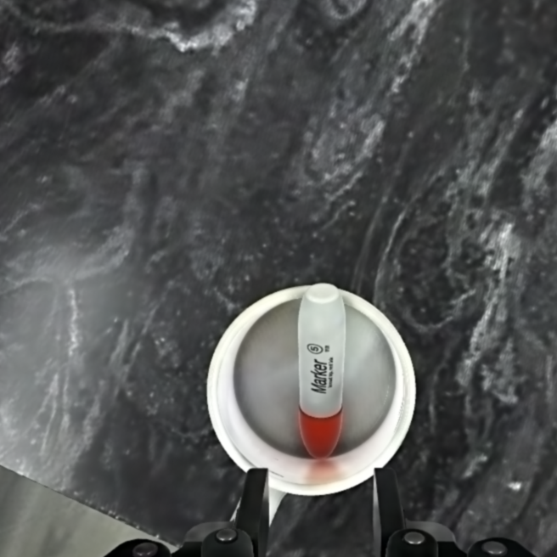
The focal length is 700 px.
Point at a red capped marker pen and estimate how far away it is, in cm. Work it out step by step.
Location: (324, 342)
Endpoints: (298, 350), (344, 350)
Apparent span = 344 − 298 = 46 px
Real span ≈ 2.0 cm
Depth = focal length × real span ÷ apparent span = 700 × 2.0 ÷ 46 = 30.4 cm
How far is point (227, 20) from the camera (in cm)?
40.1
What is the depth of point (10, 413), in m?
0.401
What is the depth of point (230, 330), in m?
0.296
